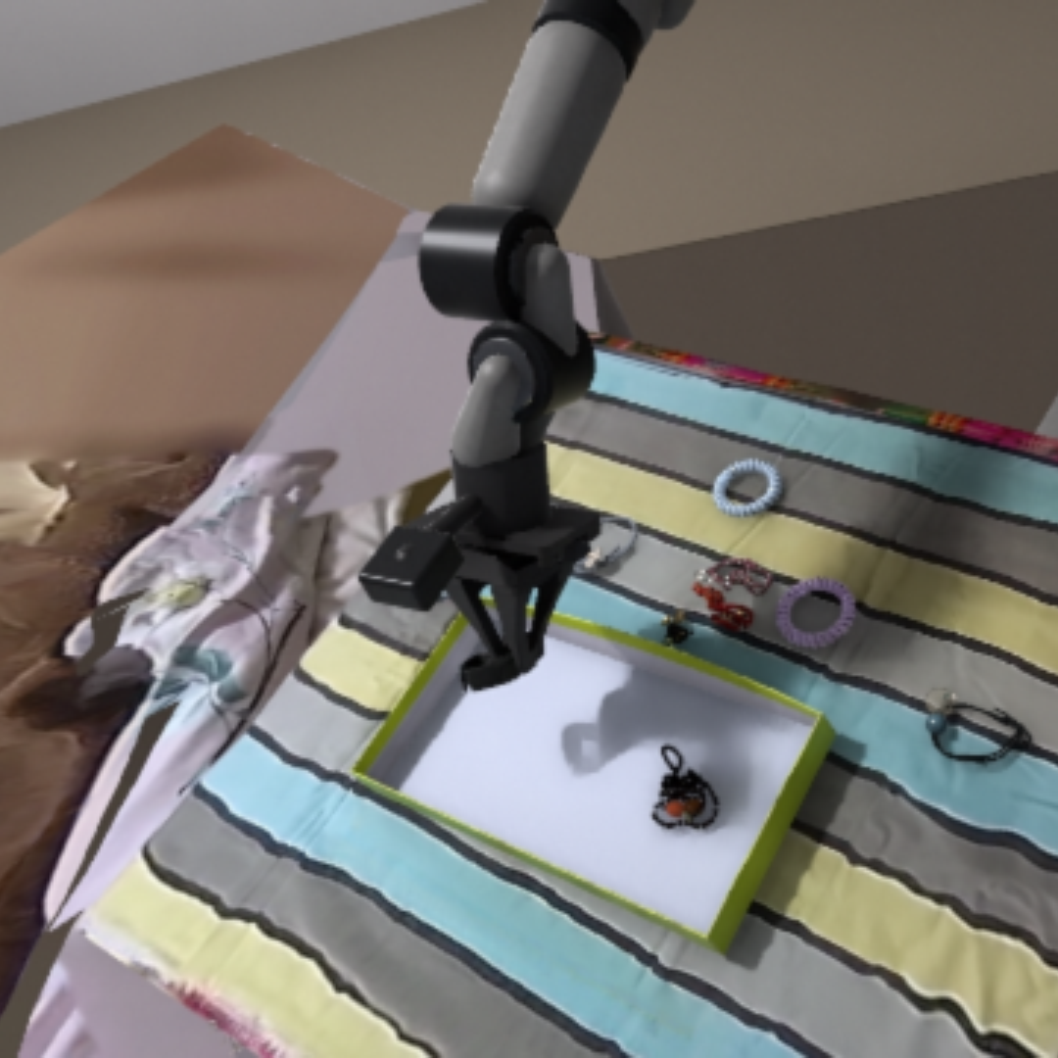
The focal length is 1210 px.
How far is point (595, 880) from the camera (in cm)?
74.0
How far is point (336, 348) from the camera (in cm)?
128.3
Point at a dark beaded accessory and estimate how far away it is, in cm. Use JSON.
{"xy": [677, 792], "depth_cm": 74.1}
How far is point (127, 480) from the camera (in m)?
1.174
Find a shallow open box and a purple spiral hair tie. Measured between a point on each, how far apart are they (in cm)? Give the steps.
Shallow open box: at (592, 827), depth: about 76.3 cm
Purple spiral hair tie: at (830, 636), depth: about 79.2 cm
Gap in the image plane: about 19.4 cm
Depth gap = 79.2 - 76.3 = 2.9 cm
Distance = sqrt(gap in the image plane^2 + depth gap^2) = sqrt(19.4^2 + 2.9^2) = 19.6 cm
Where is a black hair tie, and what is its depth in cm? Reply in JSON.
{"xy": [944, 703], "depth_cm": 73.6}
